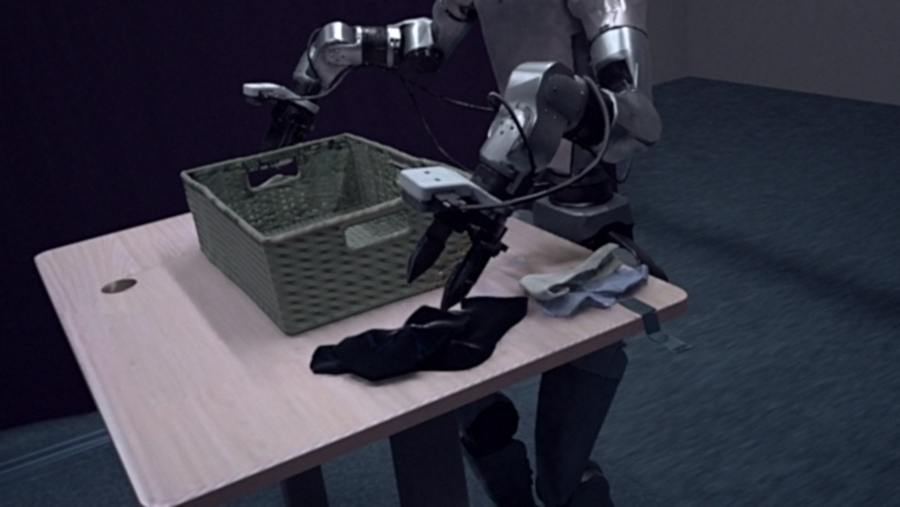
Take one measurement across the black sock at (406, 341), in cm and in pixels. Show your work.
True span ~ 14.3 cm
Edge pixels: (344, 368), (469, 316)
Span in the image = sqrt((469 - 344)**2 + (368 - 316)**2) = 135 px
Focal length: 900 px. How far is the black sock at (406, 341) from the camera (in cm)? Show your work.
Distance from the camera = focal length * true span / span in the image = 900 * 14.3 / 135 = 95.3 cm
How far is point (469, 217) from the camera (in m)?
0.864
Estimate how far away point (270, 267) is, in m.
0.971
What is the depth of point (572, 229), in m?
1.270
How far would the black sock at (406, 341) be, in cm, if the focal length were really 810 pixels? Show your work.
Distance from the camera = focal length * true span / span in the image = 810 * 14.3 / 135 = 85.8 cm
